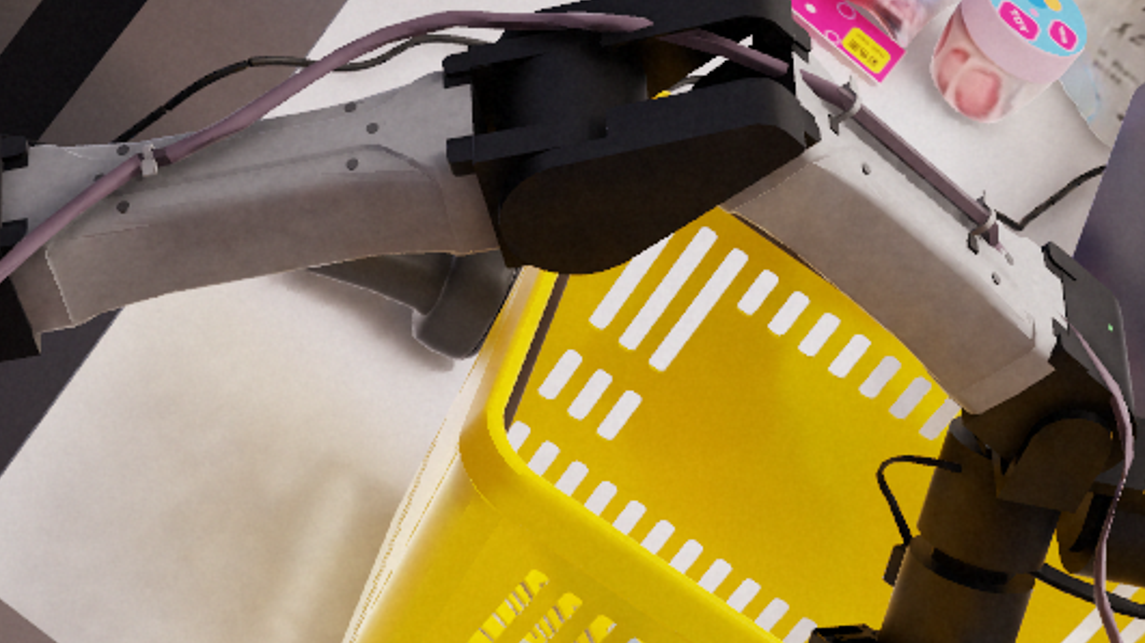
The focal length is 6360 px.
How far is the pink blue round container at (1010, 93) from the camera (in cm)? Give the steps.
Actual size ≈ 5.5 cm
Edges: (938, 38), (1019, 109)
Size in the image = √((1019 - 938)² + (109 - 38)²) = 108 px
Distance from the camera = focal length × actual size / size in the image = 6360 × 5.5 / 108 = 323.9 cm
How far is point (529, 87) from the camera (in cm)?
252.4
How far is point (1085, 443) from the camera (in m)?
2.628
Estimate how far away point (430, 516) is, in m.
2.591
